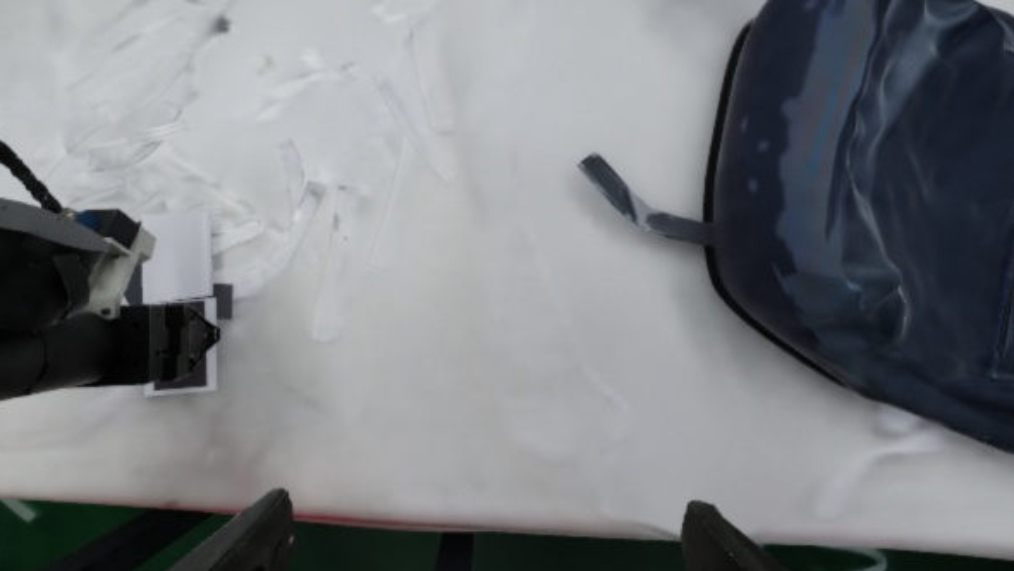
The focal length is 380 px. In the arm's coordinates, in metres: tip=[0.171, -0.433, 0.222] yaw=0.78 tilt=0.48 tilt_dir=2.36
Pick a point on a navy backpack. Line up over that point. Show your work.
Navy backpack: at (853, 88)
Going straight down, the gripper lands at: (488, 363)
Offset right in the picture ≈ 0.275 m
Offset up in the picture ≈ 0.224 m
Picture right, in the arm's axes = (cos(yaw), sin(yaw)) = (cos(0.78), sin(0.78)) = (0.711, 0.703)
Picture up, in the arm's axes = (-sin(yaw), cos(yaw)) = (-0.703, 0.711)
Move = offset right · picture right + offset up · picture up = 0.275 · (0.711, 0.703) + 0.224 · (-0.703, 0.711) = (0.038, 0.353) m
Goal = tip + move = (0.171, -0.433) + (0.038, 0.353) = (0.209, -0.080) m
Distance to move = √(0.038² + 0.353²) = 0.355 m
Already lined up (within 0.02 m)? 0.355 ≥ 0.02, so no
